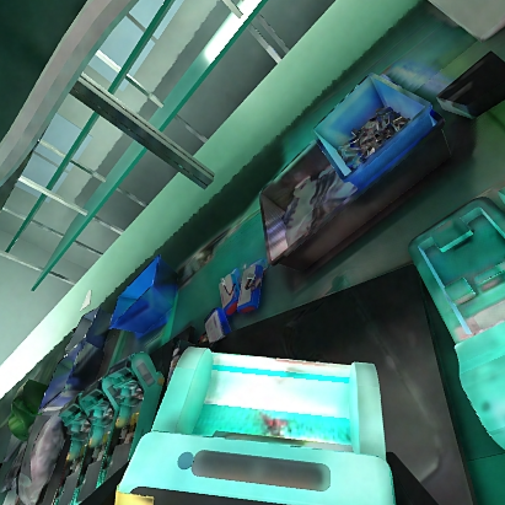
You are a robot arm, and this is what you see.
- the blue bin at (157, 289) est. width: 16.1 cm.
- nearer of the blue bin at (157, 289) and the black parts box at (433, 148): The black parts box.
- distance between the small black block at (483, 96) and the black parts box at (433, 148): 7.3 cm.
